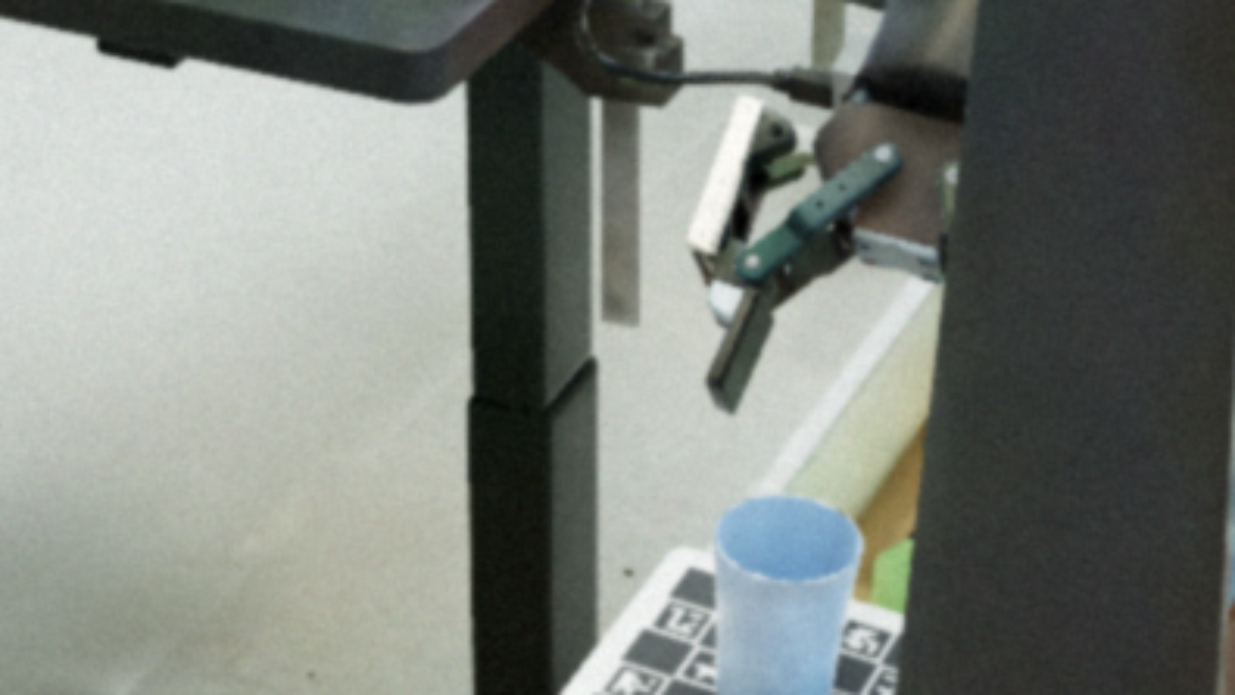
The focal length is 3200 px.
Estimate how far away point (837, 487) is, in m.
1.360
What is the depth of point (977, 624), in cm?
70.0
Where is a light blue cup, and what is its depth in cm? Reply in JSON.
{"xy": [774, 553], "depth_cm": 107.8}
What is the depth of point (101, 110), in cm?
278.0
